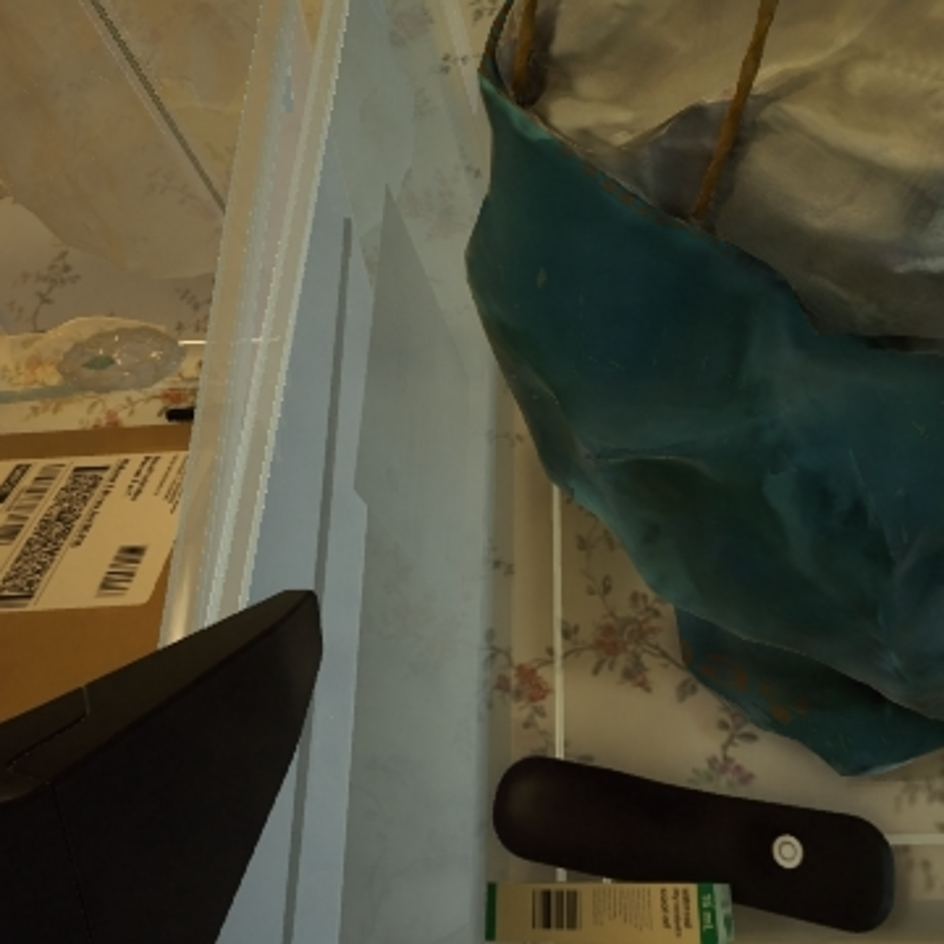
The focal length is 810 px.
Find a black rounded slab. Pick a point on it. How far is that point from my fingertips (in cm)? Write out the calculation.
Where the fingertips would meet: pixel (632, 626), depth ≈ 11.2 cm
Black rounded slab: pixel (544, 793), depth ≈ 40.1 cm
Ahead = object depth - fingertip depth = 40.1 - 11.2 = 28.9 cm
Right of the fingertips ≈ -1.2 cm
Down from the fingertips ≈ 13.7 cm
Distance = √(ahead² + right² + down²) = √(28.9² + (-1.2)² + 13.7²) = 32.0 cm
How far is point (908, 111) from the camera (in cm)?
16.0
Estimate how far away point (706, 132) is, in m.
0.196
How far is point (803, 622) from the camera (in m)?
0.277
